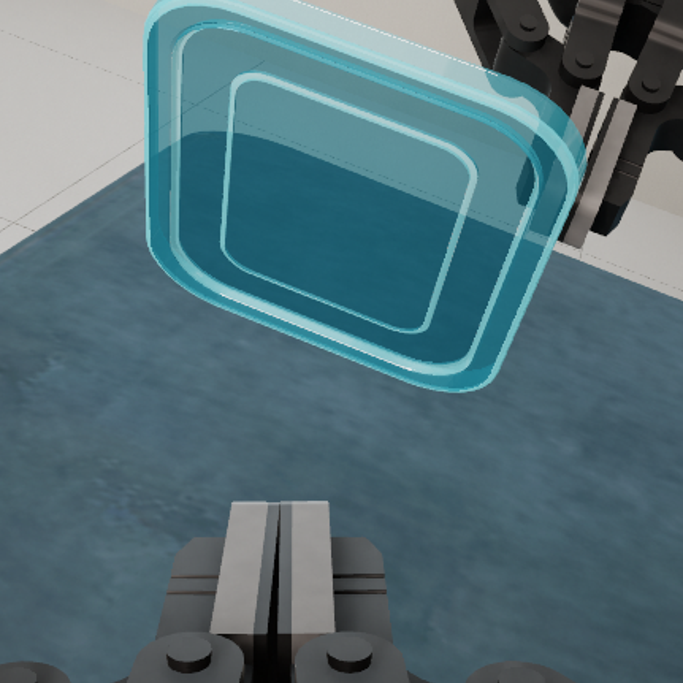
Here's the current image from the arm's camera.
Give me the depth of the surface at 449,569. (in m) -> 0.525 m.
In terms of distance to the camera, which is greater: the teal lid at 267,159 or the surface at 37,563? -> The surface at 37,563.
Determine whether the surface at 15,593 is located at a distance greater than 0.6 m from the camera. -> No.
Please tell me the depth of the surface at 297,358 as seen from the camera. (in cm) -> 63.5 cm.
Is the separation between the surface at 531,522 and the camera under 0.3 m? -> No.
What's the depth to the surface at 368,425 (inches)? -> 23.7 in.
